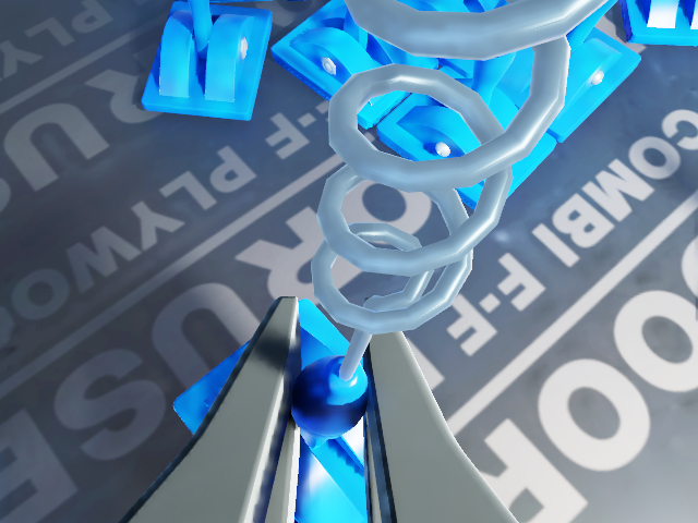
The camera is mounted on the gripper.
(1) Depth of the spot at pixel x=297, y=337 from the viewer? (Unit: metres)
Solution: 0.097 metres
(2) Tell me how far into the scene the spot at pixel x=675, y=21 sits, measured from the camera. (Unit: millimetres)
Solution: 219 millimetres
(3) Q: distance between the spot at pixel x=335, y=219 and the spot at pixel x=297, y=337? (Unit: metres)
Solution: 0.061 metres
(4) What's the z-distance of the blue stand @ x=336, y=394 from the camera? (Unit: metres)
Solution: 0.071 metres
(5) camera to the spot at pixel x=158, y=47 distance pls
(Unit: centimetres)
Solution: 21.5 centimetres
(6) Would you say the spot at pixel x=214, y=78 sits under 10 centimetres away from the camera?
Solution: No
